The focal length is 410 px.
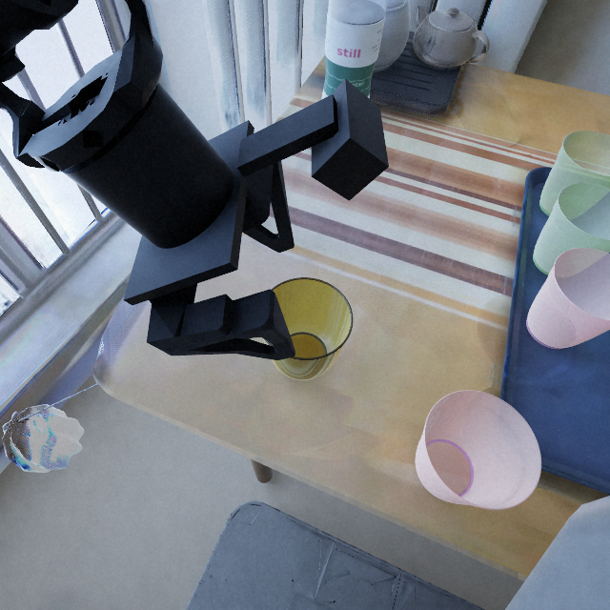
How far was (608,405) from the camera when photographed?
1.165 ft

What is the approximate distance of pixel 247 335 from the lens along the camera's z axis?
19.7cm

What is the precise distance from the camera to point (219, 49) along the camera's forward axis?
865 millimetres

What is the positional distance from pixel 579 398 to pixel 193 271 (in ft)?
1.149

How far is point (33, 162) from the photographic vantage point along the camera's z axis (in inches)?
6.87

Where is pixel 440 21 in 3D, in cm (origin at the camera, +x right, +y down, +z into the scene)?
(19.0, -39.8, 57.6)

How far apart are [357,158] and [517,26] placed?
0.642 m

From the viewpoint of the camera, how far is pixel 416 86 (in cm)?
58.0

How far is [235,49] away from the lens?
854 mm

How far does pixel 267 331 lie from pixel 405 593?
2.311 feet

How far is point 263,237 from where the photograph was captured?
305 millimetres

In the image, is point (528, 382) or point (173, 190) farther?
point (528, 382)

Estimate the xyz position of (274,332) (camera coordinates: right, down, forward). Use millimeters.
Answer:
(-15, 13, 201)

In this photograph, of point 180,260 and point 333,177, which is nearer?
point 333,177

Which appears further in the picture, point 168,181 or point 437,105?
point 437,105

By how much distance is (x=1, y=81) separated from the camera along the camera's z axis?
14.9cm

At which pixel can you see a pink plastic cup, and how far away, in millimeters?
[582, 308], 384 millimeters

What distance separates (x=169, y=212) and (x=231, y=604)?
0.721 m

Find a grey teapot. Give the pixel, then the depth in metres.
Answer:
[447,55], 0.583 metres
